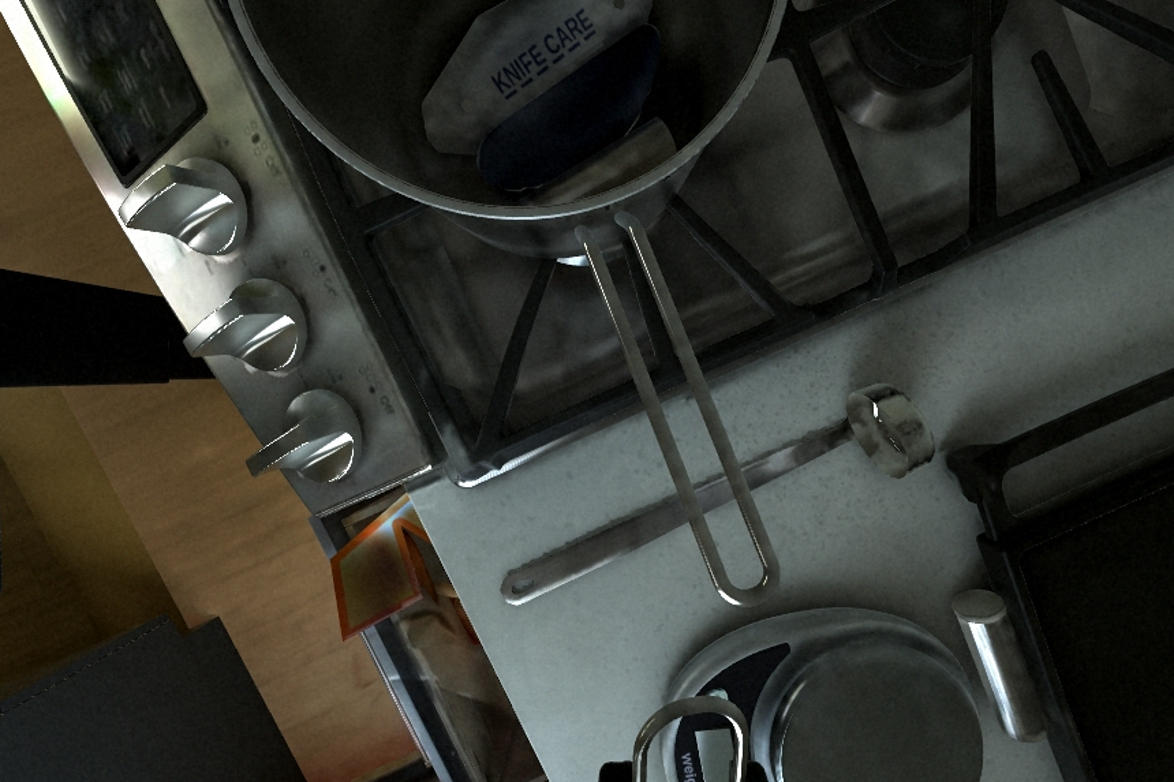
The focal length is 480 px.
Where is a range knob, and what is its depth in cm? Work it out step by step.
Position in the image: (260, 337)
Endpoints: (241, 358), (257, 278)
Size in the image = √((257 - 241)² + (358 - 278)²) = 82 px
Real size ≈ 4.7 cm
Distance from the camera = focal length × real size / size in the image = 480 × 4.7 / 82 = 27.5 cm
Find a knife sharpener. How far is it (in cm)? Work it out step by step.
Position in the image: (559, 47)
Endpoints: (434, 146), (648, 17)
Size in the image = √((648 - 434)² + (146 - 17)²) = 250 px
Real size ≈ 11.8 cm
Distance from the camera = focal length × real size / size in the image = 480 × 11.8 / 250 = 22.7 cm
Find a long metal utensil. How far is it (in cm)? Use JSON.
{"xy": [904, 431], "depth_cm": 25.4}
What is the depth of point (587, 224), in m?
0.180
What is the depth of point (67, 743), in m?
0.846
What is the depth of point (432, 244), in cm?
31.8
